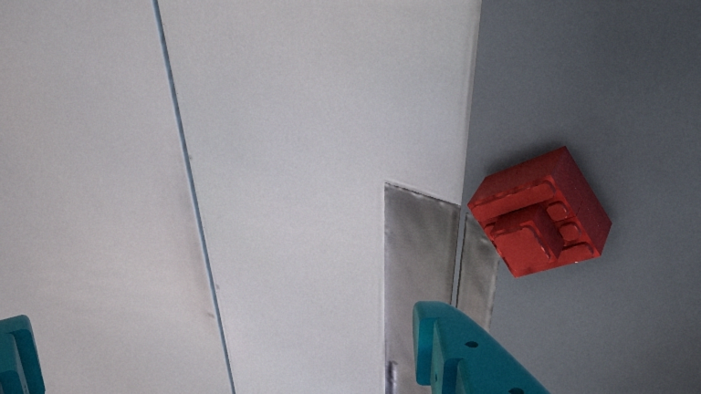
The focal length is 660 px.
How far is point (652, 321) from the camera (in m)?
0.233
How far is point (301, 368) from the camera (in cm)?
36.5
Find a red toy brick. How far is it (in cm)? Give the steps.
Pixel: (549, 212)
Edges: (511, 167), (569, 264)
Apparent span = sqrt((569 - 511)^2 + (264 - 167)^2) = 113 px
Physical span ≈ 3.7 cm
Depth = focal length * physical span / apparent span = 660 * 3.7 / 113 = 21.6 cm
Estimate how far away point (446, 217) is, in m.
0.257
